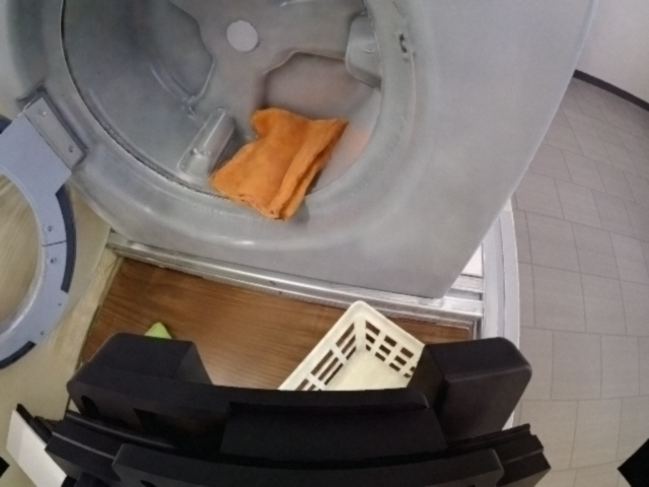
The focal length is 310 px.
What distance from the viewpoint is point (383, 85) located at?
0.427 feet

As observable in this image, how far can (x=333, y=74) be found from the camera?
220 millimetres

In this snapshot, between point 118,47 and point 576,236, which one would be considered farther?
point 576,236

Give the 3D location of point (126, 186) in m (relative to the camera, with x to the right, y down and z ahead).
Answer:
(-0.180, -0.052, 0.234)

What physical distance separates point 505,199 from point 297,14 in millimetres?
175

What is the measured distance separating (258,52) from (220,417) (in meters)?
0.239

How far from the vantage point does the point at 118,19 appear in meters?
0.161

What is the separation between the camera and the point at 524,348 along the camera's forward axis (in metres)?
1.011

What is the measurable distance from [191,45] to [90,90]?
0.312ft

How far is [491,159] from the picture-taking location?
114 millimetres

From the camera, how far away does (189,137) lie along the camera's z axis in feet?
0.860

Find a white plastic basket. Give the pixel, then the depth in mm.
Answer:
[376,372], 264 mm

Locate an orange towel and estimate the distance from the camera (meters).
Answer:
(267, 185), 0.232 meters

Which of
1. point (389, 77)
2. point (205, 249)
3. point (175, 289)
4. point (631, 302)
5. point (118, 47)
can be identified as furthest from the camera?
point (631, 302)

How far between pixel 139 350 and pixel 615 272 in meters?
1.885

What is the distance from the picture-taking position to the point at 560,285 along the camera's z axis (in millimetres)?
1115

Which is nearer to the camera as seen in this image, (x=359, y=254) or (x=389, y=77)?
(x=389, y=77)

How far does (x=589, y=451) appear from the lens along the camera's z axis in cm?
71.9

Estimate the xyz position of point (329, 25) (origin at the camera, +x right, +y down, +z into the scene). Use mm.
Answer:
(3, -147, 171)
